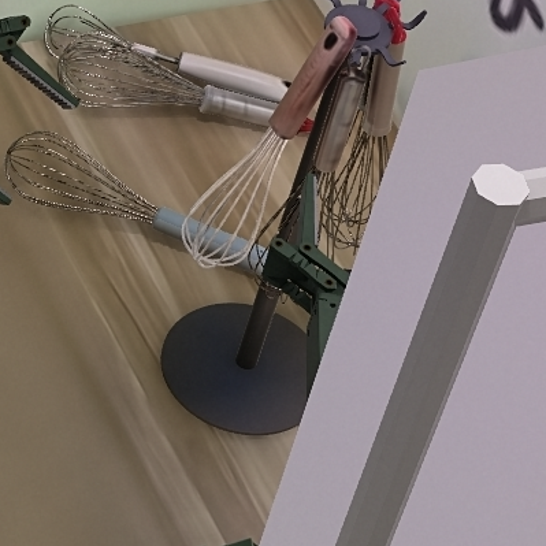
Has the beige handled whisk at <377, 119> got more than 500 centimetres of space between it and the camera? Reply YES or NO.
NO
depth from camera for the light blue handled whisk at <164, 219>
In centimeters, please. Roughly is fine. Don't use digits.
two hundred twenty-nine centimetres
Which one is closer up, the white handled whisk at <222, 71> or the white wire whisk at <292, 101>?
the white wire whisk
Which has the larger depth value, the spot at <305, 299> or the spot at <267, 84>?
the spot at <267, 84>
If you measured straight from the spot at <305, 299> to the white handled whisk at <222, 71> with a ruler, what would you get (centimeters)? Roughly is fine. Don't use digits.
sixty-four centimetres
